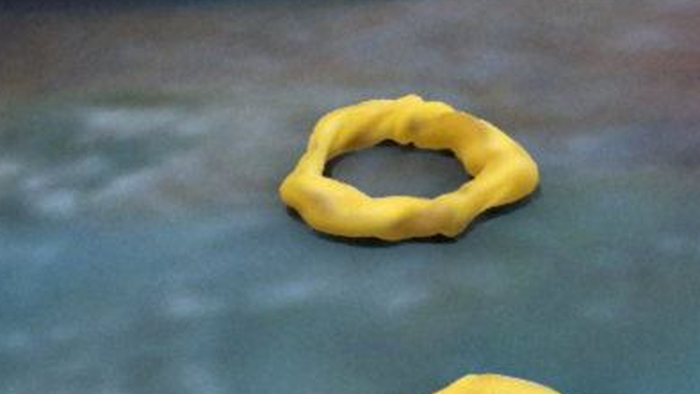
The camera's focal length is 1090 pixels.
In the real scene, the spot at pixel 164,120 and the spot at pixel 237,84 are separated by 2.8 cm, point to point.
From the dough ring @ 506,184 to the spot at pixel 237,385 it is 8.8 cm.
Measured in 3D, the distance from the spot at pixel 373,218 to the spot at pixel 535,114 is 7.8 cm.
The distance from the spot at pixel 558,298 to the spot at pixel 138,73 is 16.1 cm.
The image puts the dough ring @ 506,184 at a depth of 27.4 cm.
